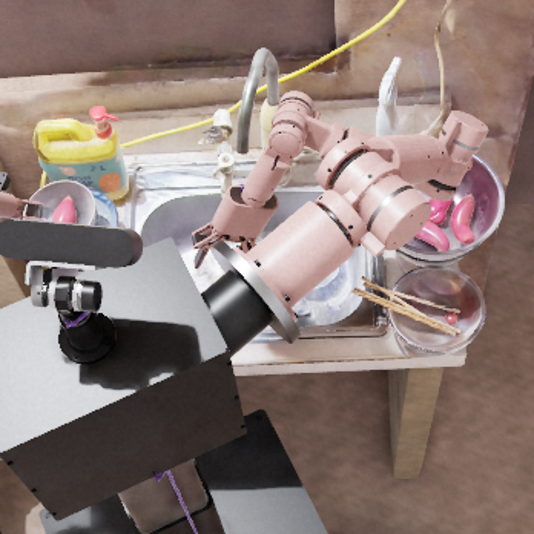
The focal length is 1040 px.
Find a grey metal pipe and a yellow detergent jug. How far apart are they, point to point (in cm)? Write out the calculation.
Grey metal pipe: at (252, 83), depth ≈ 171.0 cm
Yellow detergent jug: at (68, 146), depth ≈ 196.0 cm
Offset in the image plane ≈ 36.2 cm
Depth offset = 196.0 − 171.0 = 25.0 cm
Distance = √(offset in the image plane² + depth offset²) = √(36.2² + 25.0²) = 44.0 cm
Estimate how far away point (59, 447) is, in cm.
124.1
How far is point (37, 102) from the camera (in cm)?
205.6
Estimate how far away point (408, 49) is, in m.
1.976
